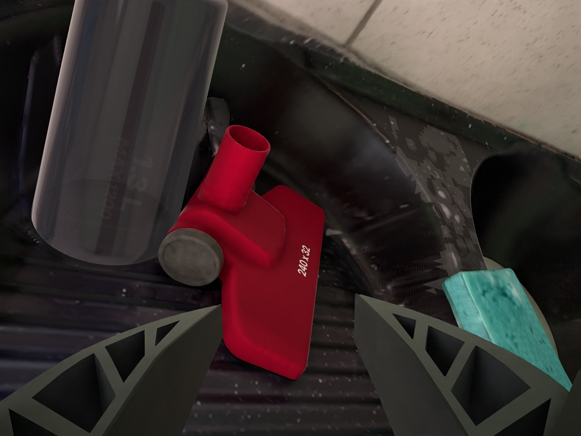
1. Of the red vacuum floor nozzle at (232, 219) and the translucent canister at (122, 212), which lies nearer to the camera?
The translucent canister
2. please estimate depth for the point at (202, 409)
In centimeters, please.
Approx. 27.1 cm
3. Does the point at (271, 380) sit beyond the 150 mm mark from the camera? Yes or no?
Yes
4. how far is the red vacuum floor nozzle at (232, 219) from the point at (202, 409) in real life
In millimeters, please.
Approx. 153 mm
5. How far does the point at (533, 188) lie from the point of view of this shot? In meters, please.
Approx. 0.727 m
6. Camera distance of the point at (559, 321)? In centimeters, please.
Approx. 73.5 cm
